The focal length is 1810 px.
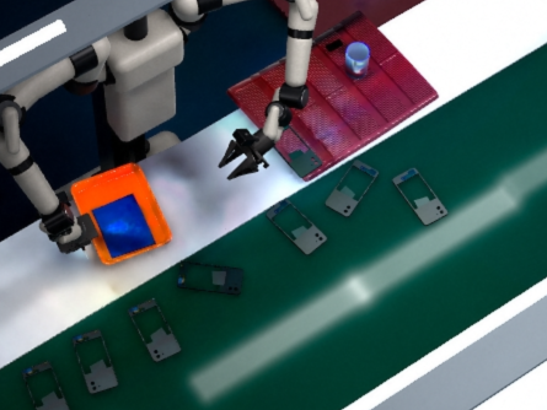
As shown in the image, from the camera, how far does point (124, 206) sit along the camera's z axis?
465.0 cm

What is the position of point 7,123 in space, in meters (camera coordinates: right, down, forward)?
(-0.604, -0.186, 4.132)

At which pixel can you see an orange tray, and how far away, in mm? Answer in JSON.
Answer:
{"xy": [94, 194], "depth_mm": 4666}

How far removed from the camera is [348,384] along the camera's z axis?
4.44 m

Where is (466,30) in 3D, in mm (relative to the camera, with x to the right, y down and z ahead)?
(528, -479, 4942)

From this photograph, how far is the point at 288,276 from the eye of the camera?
4.58 m

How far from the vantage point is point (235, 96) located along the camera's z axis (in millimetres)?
4803

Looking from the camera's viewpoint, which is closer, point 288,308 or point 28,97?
point 28,97

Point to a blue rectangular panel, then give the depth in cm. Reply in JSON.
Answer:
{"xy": [116, 226], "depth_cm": 462.2}

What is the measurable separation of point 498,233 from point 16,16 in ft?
6.41

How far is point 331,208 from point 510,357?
145.0cm

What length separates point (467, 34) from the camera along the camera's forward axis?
194.26 inches

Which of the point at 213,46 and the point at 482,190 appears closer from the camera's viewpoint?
the point at 482,190

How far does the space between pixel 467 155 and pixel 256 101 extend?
577 mm

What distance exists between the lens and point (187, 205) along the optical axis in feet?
15.29

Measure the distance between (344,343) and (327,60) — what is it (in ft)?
2.71

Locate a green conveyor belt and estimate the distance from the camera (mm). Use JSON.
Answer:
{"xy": [310, 334], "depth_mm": 4501}

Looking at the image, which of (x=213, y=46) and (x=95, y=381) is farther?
(x=213, y=46)

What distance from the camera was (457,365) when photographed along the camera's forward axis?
3259 mm

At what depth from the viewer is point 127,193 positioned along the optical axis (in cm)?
467.0
